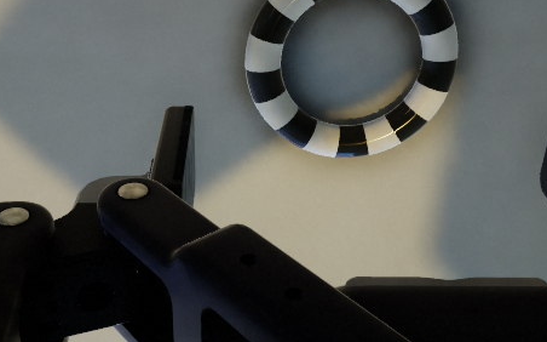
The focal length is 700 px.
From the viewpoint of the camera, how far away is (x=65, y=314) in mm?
114

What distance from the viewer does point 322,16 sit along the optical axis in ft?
0.656

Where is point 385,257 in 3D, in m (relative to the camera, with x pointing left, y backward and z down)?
(-0.038, -0.241, 0.029)

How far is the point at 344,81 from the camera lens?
0.688 ft

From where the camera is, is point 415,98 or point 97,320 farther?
point 415,98

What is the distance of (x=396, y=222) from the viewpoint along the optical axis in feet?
0.770

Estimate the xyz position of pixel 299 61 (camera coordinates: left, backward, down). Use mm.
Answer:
(-8, -206, -32)

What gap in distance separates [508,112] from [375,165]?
0.143 feet

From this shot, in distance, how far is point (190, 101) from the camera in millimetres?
210

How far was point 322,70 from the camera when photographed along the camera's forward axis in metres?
0.208

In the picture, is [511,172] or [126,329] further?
[511,172]

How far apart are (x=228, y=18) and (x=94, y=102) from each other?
48 mm

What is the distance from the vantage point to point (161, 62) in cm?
20.4

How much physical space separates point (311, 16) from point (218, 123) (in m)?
0.043

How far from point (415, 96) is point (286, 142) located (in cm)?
4.2

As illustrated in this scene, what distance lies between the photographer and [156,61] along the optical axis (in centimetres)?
20.4

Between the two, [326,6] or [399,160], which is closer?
[326,6]
